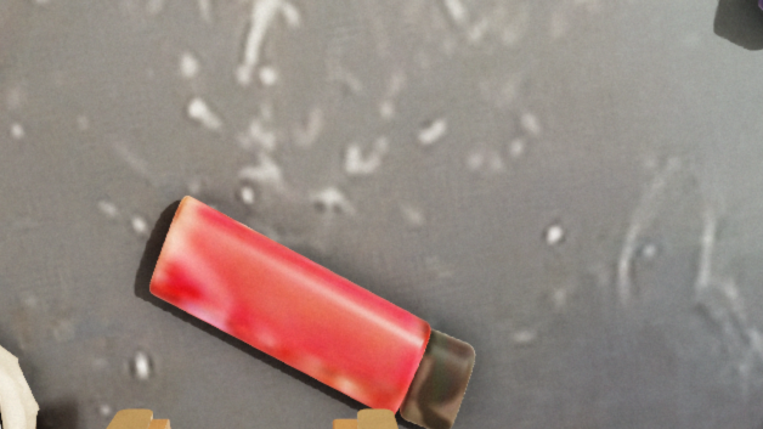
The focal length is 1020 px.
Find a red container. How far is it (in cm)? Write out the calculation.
Pixel: (333, 319)
Edges: (164, 241), (462, 396)
Apparent span = sqrt((462 - 164)^2 + (396 - 241)^2) = 336 px
Physical span ≈ 7.7 cm
Depth = focal length * physical span / apparent span = 1020 * 7.7 / 336 = 23.4 cm
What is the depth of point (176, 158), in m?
0.238
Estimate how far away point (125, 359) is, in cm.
25.0
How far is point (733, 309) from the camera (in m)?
0.242
